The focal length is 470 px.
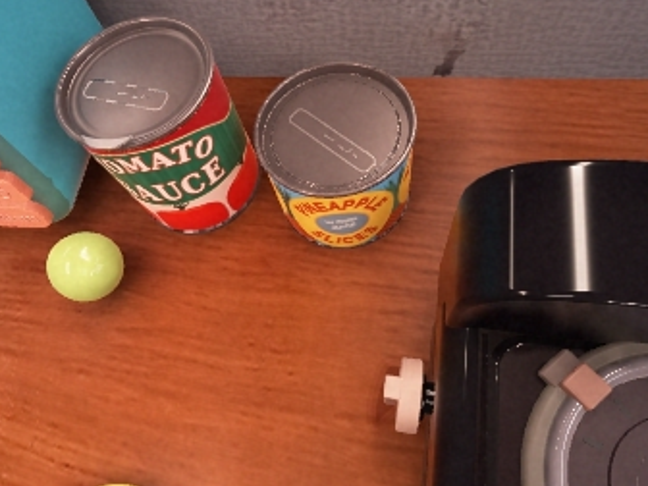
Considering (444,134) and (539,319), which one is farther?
(444,134)

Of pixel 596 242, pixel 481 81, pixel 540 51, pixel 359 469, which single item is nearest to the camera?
pixel 596 242

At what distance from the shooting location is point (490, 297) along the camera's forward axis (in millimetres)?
132

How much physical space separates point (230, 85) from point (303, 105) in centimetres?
9.8

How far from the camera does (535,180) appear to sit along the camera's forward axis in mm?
138

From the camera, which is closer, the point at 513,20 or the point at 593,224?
the point at 593,224

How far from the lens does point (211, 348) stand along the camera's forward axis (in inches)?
8.75

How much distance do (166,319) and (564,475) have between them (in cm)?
17.7

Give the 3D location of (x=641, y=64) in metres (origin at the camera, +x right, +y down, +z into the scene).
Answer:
(0.156, -0.088, 0.245)

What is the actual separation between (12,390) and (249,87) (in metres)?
0.208

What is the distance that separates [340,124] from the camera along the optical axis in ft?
0.664

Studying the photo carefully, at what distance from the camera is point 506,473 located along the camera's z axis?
140 millimetres

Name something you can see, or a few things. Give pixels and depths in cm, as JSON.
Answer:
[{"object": "tomato sauce can", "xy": [191, 195], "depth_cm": 21.5}, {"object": "light green fruit", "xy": [81, 272], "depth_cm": 21.2}, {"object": "stove knob", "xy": [407, 411], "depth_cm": 16.5}]

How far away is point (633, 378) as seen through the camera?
0.475 feet

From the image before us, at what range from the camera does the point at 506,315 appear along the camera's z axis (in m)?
0.142

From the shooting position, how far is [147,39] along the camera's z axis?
0.660 feet

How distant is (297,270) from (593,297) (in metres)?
0.137

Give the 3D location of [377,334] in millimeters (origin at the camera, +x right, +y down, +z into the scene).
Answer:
(23, 42, 216)
